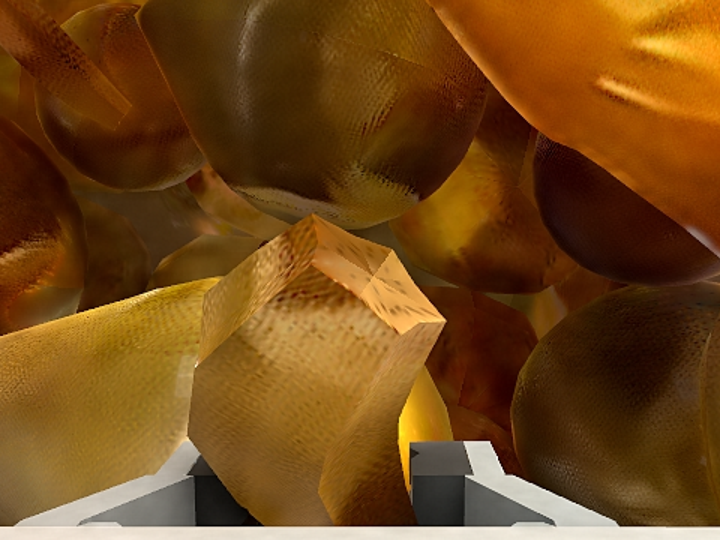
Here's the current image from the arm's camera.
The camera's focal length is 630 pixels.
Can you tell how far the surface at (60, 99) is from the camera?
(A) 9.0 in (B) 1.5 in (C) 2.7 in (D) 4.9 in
A
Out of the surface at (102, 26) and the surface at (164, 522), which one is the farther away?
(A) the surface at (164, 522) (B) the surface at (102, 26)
B
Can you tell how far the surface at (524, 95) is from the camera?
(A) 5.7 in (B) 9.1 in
A
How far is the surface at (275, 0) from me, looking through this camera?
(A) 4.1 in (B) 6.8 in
B
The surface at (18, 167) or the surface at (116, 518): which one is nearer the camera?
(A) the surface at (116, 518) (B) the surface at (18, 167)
A
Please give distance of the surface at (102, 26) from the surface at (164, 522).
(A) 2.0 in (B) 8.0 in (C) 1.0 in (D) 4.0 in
B
